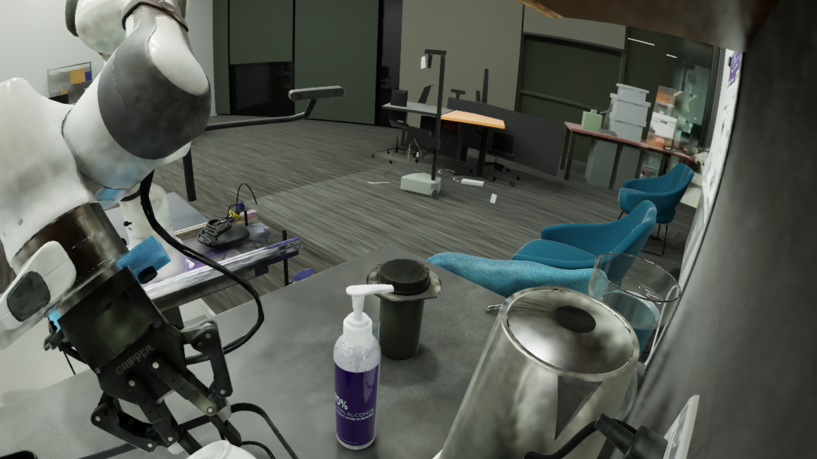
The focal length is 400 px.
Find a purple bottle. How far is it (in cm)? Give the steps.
Position in the image: (353, 401)
Opposite edges: (333, 362), (379, 368)
Size in pixels = √((379 − 333)² + (368 − 362)²) = 46 px
Physical size ≈ 4.6 cm
Depth = focal length × physical size / size in pixels = 400 × 4.6 / 46 = 40.0 cm
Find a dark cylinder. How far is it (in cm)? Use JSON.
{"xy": [402, 336], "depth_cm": 55.7}
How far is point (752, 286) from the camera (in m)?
0.14
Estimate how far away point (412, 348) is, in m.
0.58
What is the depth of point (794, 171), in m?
0.10
